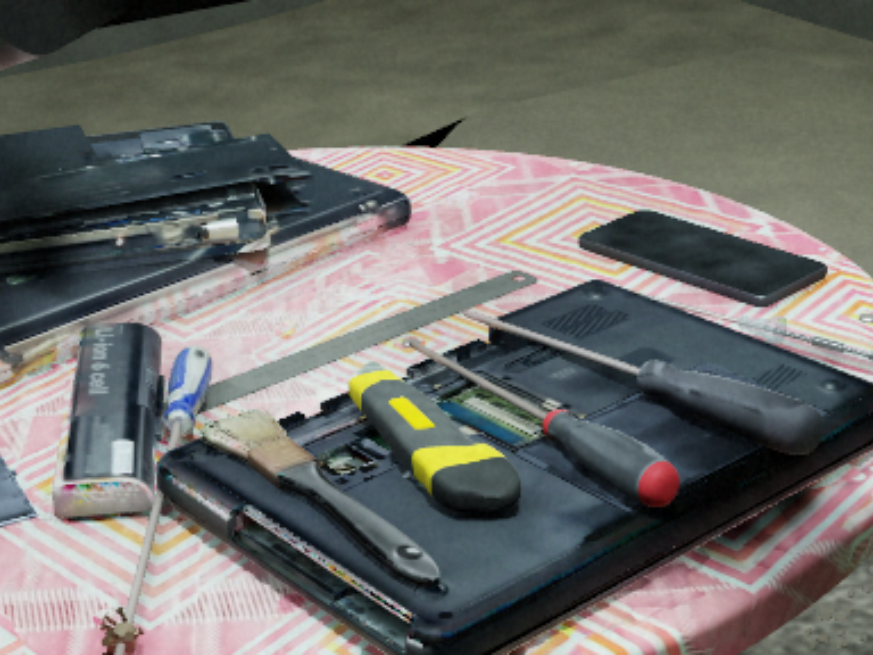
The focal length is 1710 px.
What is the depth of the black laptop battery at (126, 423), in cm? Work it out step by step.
Actual size: about 5.5 cm
Edge pixels: (66, 415), (163, 428)
Apparent size = sqrt((163 - 66)^2 + (428 - 415)^2) = 98 px
Distance from the camera = focal length * actual size / apparent size = 1710 * 5.5 / 98 = 96.0 cm
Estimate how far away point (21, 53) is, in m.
0.269
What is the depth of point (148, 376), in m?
1.013
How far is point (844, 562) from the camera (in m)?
0.849
